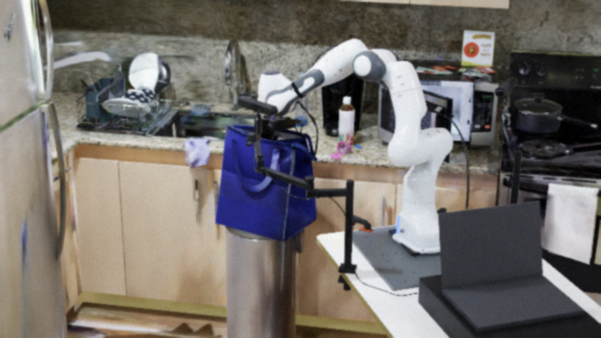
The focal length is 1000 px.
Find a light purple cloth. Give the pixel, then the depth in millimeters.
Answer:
[199, 159], 4130 millimeters

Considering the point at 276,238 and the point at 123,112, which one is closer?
the point at 276,238

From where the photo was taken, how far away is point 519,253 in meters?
3.044

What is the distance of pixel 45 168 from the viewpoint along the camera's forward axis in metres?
3.714

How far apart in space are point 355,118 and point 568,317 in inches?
66.72

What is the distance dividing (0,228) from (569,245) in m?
2.106

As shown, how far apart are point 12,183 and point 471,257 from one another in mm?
1602

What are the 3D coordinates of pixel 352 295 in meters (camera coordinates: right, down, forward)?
(0.225, 0.545, 4.296)

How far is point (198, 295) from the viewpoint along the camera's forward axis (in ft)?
14.594

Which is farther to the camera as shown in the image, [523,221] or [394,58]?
[394,58]

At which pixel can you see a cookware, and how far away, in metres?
(540, 103), 4.142 metres

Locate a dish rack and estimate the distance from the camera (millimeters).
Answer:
(93, 114), 4408 millimeters

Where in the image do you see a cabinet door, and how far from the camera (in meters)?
[166, 246], 4.392 meters

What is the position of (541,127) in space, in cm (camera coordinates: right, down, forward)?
(99.2, -17.2, 410.0)

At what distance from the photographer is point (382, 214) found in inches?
161.24

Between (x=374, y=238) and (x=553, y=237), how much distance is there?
0.775m

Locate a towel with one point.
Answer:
[564, 227]

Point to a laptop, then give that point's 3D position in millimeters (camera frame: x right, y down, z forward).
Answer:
[489, 296], at (559, 376, 2942)

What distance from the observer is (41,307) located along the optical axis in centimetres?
376.8

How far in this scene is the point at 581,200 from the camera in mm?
3780

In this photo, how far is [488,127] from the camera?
4.097 metres

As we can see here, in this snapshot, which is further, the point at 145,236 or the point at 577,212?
the point at 145,236

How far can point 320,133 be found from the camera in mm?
4321
